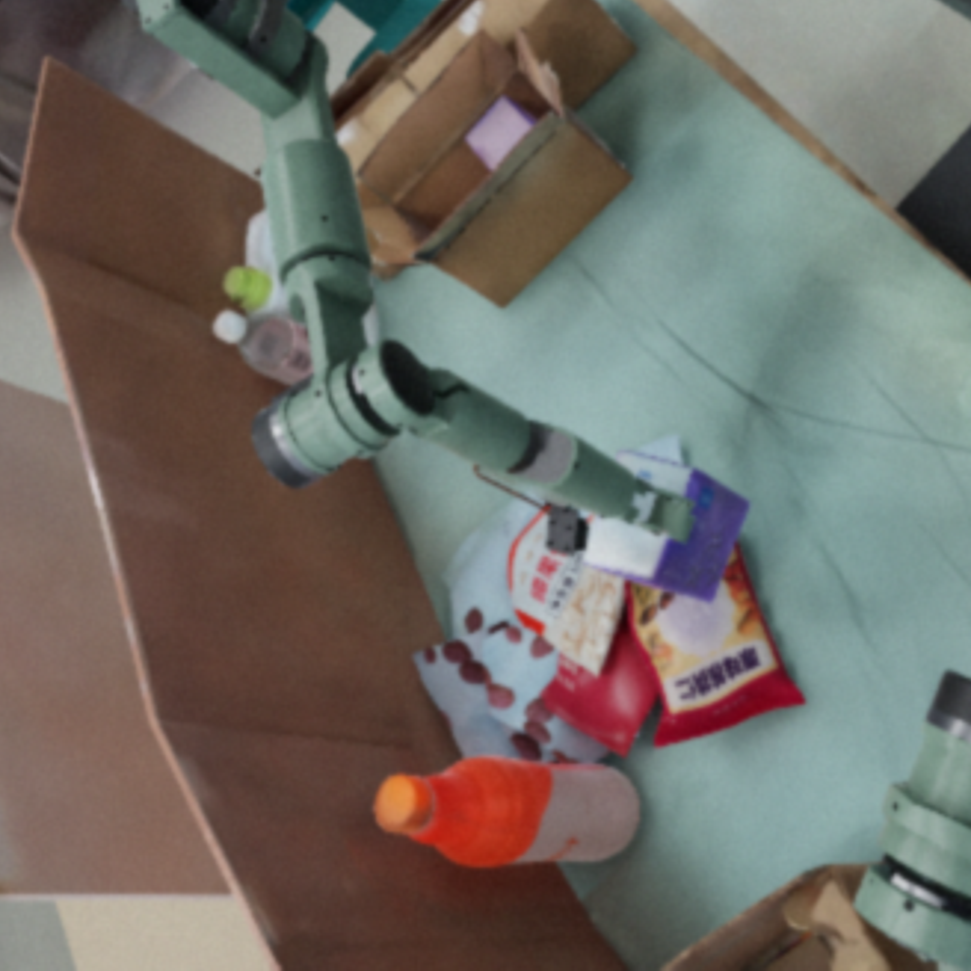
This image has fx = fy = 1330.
The scene depth at the red snack packet @ 626,706 is 1.25 m.
The orange drink bottle @ 560,815 is roughly 0.08 m across.
The real width of the brown cardboard box @ 507,202 is about 0.25 m.
Of the orange drink bottle @ 560,815 and the white snack sachet @ 460,697, the one farther from the camera is the white snack sachet.
The camera is separated from the brown cardboard box @ 507,202 by 1.43 m.
